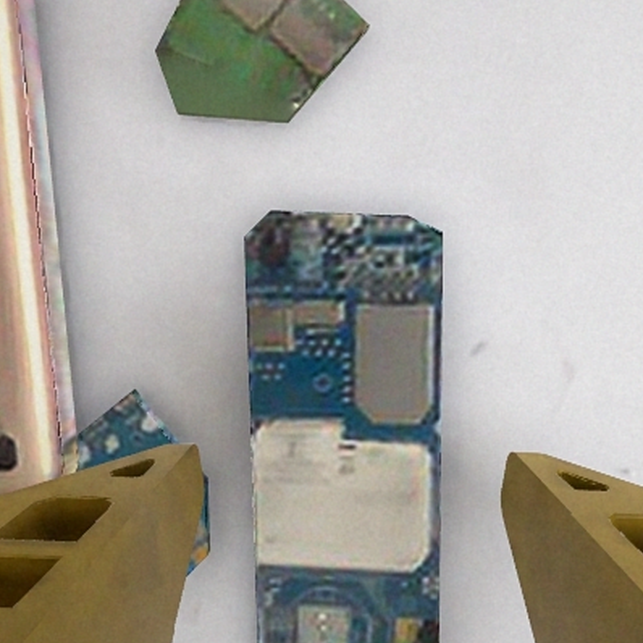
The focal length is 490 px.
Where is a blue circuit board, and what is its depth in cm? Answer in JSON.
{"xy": [320, 310], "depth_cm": 11.5}
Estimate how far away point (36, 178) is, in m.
0.11
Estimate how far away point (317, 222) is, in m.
0.11
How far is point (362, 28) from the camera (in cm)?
10.9
